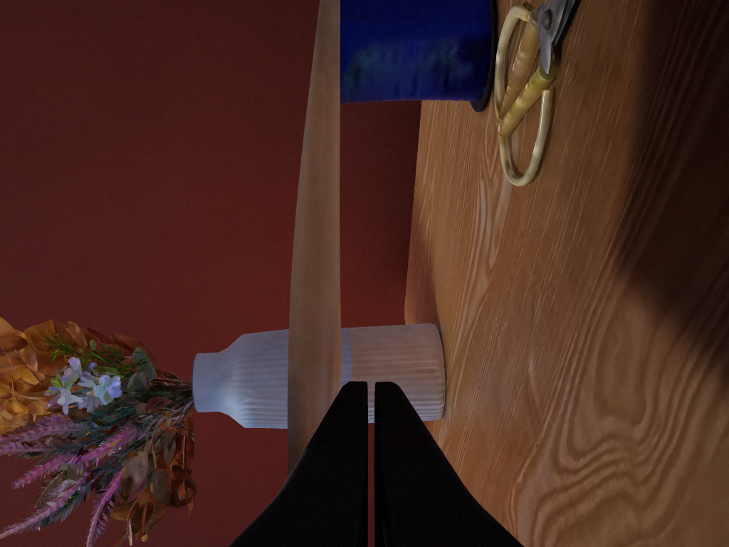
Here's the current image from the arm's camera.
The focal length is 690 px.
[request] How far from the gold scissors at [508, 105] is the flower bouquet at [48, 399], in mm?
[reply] 584 millimetres
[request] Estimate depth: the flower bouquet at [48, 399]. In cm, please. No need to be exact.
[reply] 72 centimetres
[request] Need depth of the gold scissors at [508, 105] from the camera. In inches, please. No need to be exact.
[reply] 15 inches
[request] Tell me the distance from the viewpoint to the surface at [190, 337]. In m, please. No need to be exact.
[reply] 1.01 metres
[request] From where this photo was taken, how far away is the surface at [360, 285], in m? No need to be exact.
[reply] 1.01 metres
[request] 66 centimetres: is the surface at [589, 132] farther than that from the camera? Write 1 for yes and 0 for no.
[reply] 0
